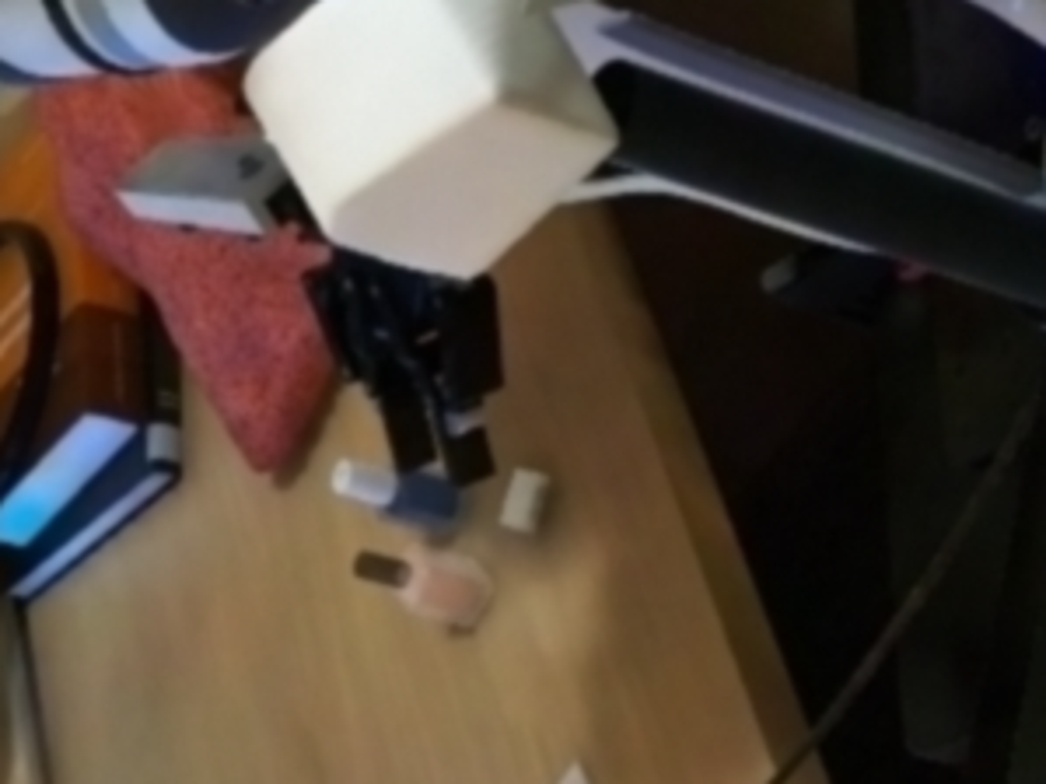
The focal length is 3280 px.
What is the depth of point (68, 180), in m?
1.80
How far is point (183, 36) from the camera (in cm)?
140.9
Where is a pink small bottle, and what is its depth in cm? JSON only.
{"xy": [456, 596], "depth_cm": 157.8}
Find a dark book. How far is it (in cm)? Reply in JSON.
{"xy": [64, 547], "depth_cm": 198.8}
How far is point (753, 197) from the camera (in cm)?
94.9
